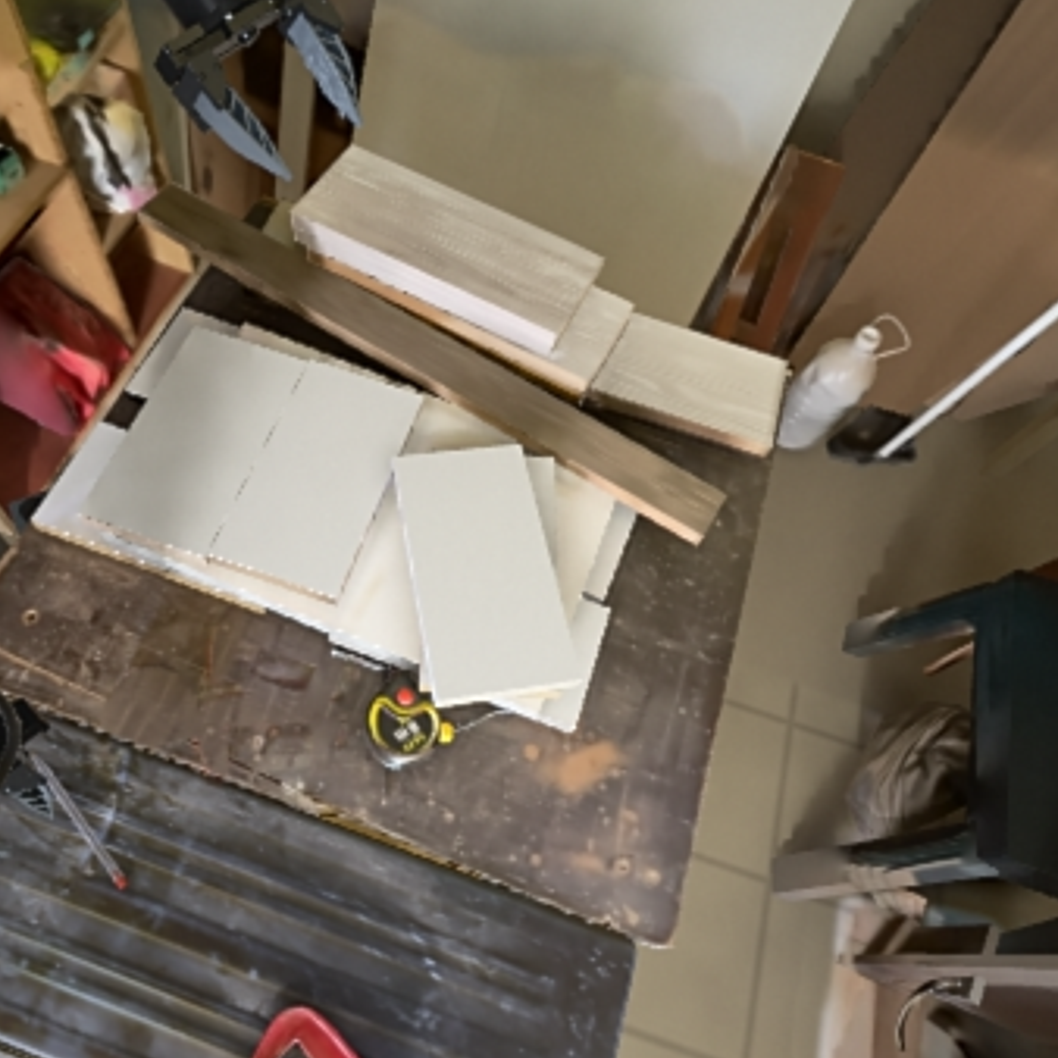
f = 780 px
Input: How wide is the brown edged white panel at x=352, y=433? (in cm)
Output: 12.7cm.
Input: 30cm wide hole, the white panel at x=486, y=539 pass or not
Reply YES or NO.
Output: YES.
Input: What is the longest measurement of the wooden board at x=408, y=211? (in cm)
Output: 30.9cm.
